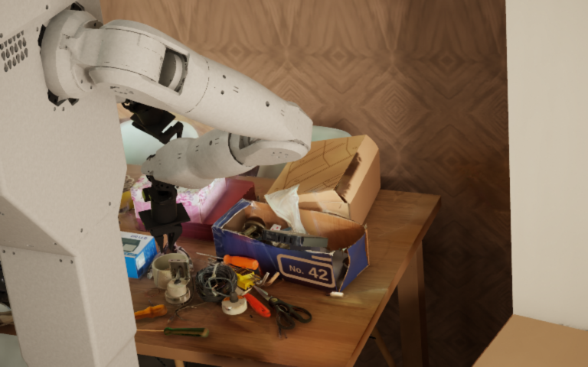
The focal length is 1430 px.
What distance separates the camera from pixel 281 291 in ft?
10.797

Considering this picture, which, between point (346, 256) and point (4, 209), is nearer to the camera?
point (4, 209)

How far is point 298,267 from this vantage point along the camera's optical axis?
3279 millimetres

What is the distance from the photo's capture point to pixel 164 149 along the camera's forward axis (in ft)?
10.004

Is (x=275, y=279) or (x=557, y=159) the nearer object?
(x=557, y=159)

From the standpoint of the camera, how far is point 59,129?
2537 millimetres

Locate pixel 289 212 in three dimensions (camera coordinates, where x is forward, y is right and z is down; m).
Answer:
(3.392, -0.010, 0.070)

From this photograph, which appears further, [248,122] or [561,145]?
[561,145]

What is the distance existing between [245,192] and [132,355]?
0.836 m

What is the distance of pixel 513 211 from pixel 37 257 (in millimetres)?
996

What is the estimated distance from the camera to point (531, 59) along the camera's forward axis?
282.0 centimetres

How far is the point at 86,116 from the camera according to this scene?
2617mm

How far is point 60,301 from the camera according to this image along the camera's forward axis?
271.7 centimetres

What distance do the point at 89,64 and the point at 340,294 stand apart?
102.5 cm

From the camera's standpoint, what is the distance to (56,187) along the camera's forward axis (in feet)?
8.363

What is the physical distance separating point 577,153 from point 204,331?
897 millimetres

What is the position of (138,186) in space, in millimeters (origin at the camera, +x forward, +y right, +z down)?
(3531, -384, 8)
